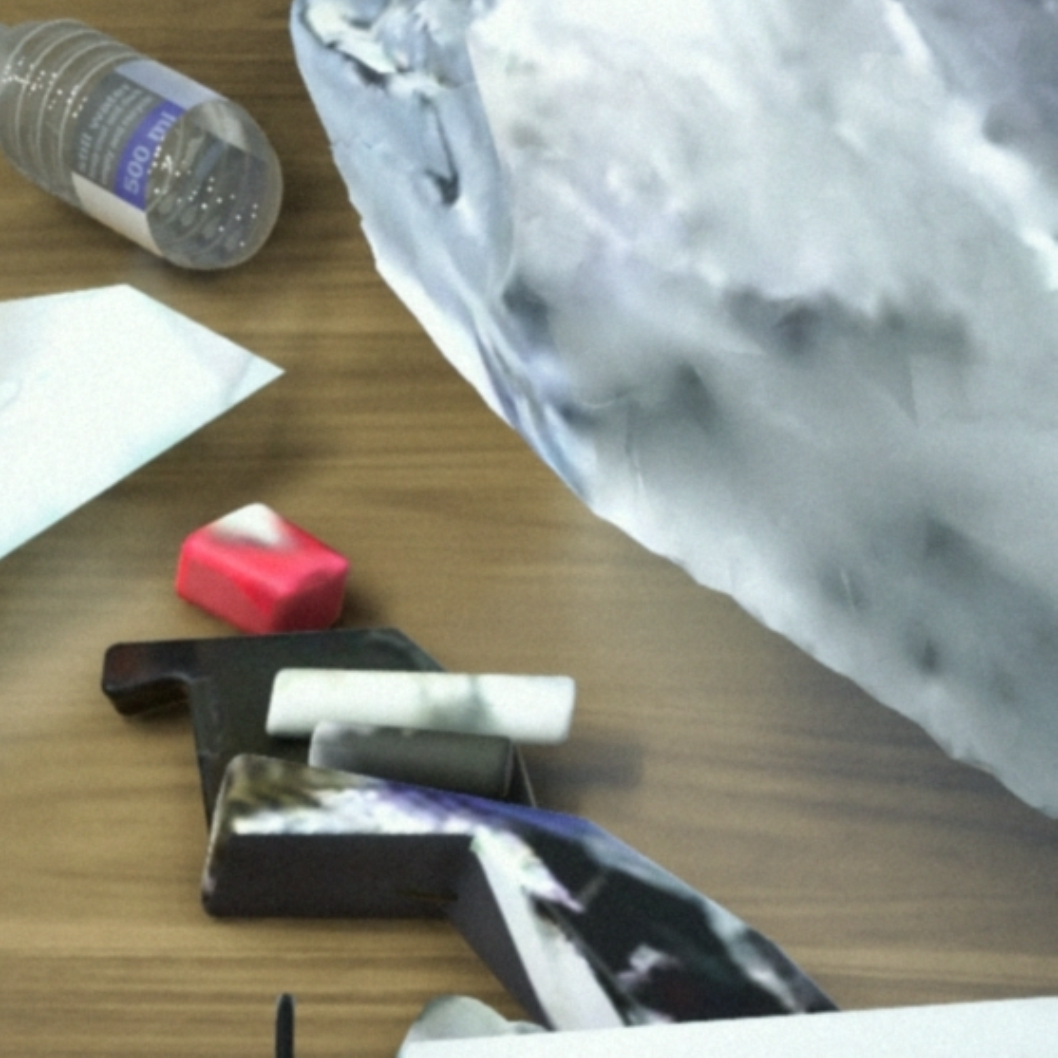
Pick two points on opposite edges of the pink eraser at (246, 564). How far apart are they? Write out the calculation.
True size ≈ 5.2 cm
Edges: (192, 535), (339, 614)
Apparent size = √((339 - 192)² + (614 - 535)²) = 167 px
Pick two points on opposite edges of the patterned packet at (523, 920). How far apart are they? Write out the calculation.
True size ≈ 5.2 cm
Edges: (502, 985), (560, 813)
Apparent size = √((560 - 502)² + (985 - 813)²) = 182 px
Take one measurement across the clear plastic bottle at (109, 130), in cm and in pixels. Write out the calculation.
True size ≈ 5.6 cm
Edges: (69, 200), (150, 59)
Apparent size = √((150 - 69)² + (200 - 59)²) = 163 px
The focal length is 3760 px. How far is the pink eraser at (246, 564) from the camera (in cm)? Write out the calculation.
Depth = focal length · true size / apparent size = 3760 · 5.2 / 167 = 117.1 cm
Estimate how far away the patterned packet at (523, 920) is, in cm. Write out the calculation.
Depth = focal length · true size / apparent size = 3760 · 5.2 / 182 = 107.4 cm
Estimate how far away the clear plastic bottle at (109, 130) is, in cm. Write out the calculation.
Depth = focal length · true size / apparent size = 3760 · 5.6 / 163 = 129.2 cm
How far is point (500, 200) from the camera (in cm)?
103.8
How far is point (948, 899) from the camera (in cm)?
105.0
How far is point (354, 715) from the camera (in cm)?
108.4
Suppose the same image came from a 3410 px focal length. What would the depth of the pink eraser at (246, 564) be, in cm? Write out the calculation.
Depth = focal length · true size / apparent size = 3410 · 5.2 / 167 = 106.2 cm
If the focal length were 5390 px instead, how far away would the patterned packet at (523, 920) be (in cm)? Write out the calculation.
Depth = focal length · true size / apparent size = 5390 · 5.2 / 182 = 154.0 cm
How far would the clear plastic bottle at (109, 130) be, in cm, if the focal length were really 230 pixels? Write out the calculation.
Depth = focal length · true size / apparent size = 230 · 5.6 / 163 = 7.9 cm
